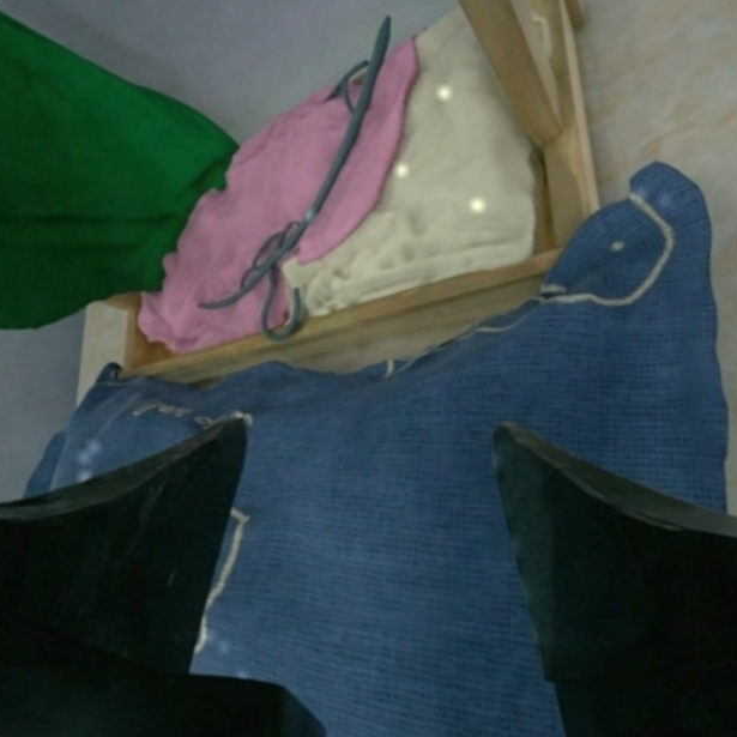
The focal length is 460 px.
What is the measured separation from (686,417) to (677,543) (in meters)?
0.195

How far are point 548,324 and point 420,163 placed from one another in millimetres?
179

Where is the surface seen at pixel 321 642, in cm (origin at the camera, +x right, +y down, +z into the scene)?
(-2.3, 13.2, 21.9)

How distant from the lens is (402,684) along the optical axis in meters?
0.207

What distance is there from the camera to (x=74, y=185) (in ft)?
1.457

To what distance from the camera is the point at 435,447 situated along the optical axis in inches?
8.97

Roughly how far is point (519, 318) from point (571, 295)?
4.1 cm

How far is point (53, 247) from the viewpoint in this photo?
44.5 centimetres

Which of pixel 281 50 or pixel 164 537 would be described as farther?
pixel 281 50

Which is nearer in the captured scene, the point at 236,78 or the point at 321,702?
the point at 321,702

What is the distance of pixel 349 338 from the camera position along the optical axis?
42.6cm

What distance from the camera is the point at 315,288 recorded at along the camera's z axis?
1.325ft

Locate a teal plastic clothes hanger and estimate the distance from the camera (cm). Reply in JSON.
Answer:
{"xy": [373, 64], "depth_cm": 37.3}

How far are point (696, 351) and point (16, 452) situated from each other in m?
0.939

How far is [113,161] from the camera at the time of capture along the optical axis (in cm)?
45.8

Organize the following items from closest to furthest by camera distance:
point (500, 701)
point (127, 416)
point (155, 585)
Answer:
point (155, 585), point (500, 701), point (127, 416)

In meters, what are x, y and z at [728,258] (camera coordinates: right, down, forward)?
(0.223, -0.068, 0.292)

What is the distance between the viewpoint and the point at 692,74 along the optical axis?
322 mm
